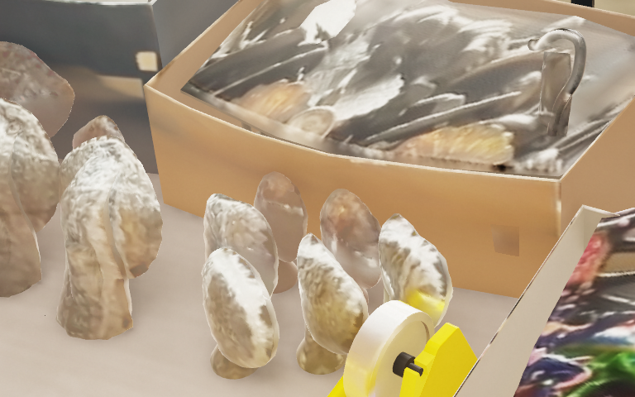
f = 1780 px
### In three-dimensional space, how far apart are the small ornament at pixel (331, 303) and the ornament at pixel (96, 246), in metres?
0.21 metres

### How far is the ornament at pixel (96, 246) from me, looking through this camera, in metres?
1.46 metres

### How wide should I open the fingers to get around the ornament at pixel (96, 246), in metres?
0.08 metres

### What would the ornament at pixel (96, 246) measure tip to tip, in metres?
0.17 metres

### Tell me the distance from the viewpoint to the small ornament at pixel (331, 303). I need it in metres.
1.39 metres

